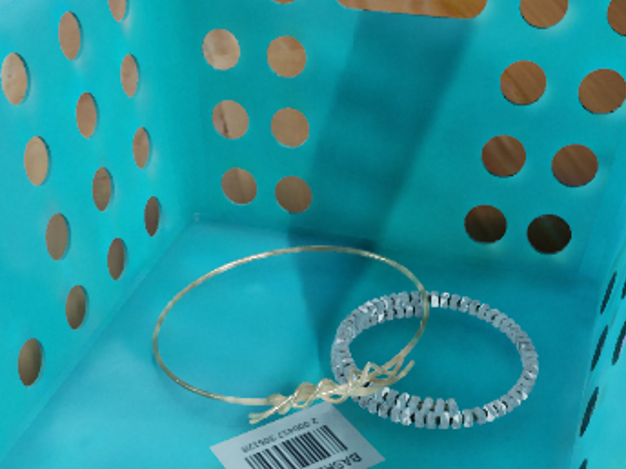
Query: Tell me the distance between the point at (288, 315) and the thin knotted hoop bangle @ (355, 389). In centimeters, please.
Result: Around 6cm, point to point.
Query: For the log: distance between the point at (594, 239) and the point at (563, 117)? In centimeters, please.
Result: 5cm
Query: I want to know how far the point at (392, 26) is from the point at (219, 299). In centimeters, please.
Result: About 11cm.
Query: Give me the range from the camera to the thin knotted hoop bangle @ (355, 389). In centimeters, please.
Result: Estimated at 31cm.
Query: Any idea how far the point at (514, 29) is from the point at (164, 168)? In centimeters, please.
Result: I'd say 14cm.
